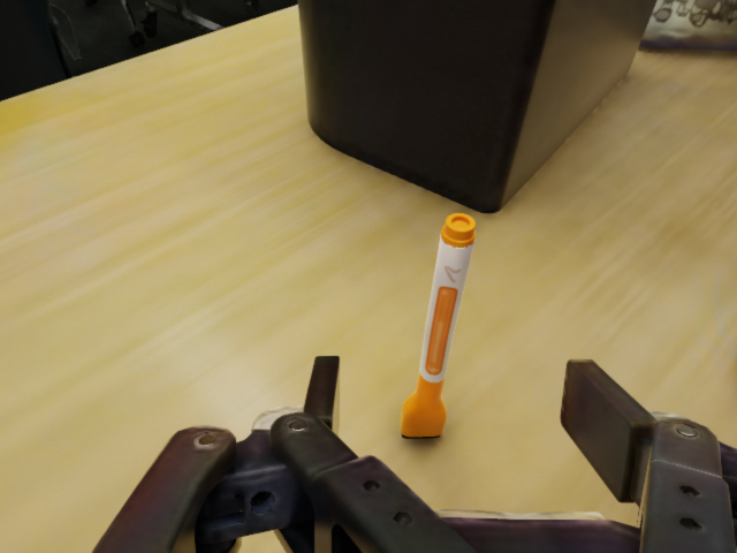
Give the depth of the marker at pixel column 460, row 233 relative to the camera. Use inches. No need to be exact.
6 inches or so.
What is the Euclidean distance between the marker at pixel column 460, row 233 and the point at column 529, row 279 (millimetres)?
Somewhere around 174 millimetres.
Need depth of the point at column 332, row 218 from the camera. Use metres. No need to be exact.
The point at column 332, row 218 sits about 0.35 metres away.
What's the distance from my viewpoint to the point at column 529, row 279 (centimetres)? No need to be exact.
It's about 32 centimetres away.
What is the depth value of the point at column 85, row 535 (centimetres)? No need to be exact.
21 centimetres from the camera.
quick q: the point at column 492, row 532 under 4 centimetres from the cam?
No
